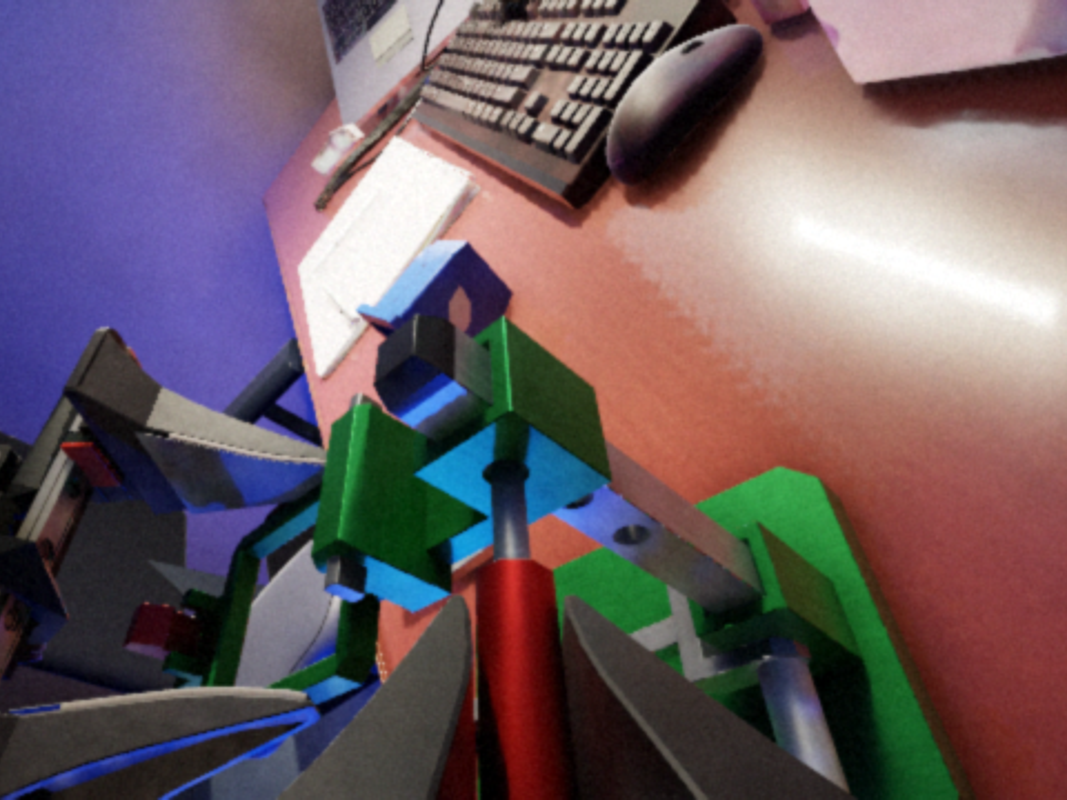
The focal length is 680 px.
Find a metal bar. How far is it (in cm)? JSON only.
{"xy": [612, 514], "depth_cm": 14.1}
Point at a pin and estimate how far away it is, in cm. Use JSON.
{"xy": [512, 721], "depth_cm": 8.7}
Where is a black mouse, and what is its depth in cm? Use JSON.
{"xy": [676, 94], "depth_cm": 36.8}
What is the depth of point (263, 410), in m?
1.056
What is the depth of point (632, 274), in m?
0.368
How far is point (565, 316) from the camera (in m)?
0.394
